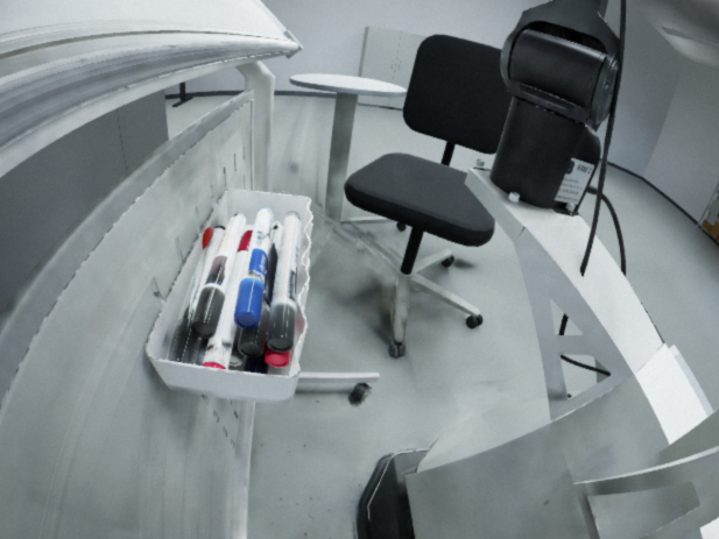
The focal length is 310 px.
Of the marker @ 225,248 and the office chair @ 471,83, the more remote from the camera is the office chair.
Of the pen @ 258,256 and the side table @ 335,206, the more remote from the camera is the side table.
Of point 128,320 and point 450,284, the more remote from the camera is point 450,284.
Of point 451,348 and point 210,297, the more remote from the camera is point 451,348.
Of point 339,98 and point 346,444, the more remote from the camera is point 339,98.
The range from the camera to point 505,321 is 1.17 metres.
